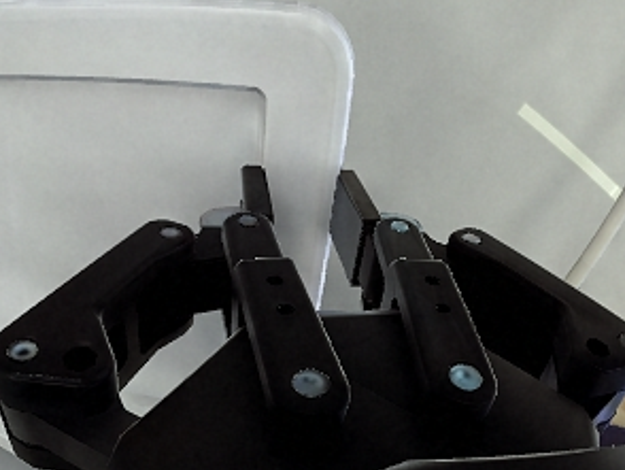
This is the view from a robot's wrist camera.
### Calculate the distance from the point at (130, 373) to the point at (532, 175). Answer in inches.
10.4

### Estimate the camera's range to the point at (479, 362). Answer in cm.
8.1

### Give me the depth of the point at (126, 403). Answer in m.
0.221

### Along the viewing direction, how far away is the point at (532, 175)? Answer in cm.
29.5

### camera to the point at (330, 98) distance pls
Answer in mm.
147

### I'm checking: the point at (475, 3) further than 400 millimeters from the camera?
no

